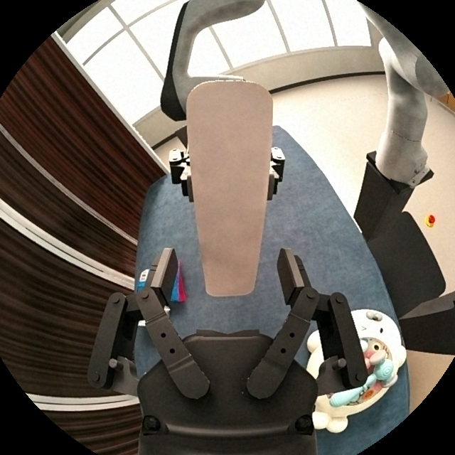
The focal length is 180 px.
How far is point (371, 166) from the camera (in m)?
0.416
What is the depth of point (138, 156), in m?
0.717
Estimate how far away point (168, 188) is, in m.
0.760
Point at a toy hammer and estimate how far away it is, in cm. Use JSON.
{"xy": [379, 359], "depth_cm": 15.6}
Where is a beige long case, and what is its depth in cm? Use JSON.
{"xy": [229, 214], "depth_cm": 13.3}
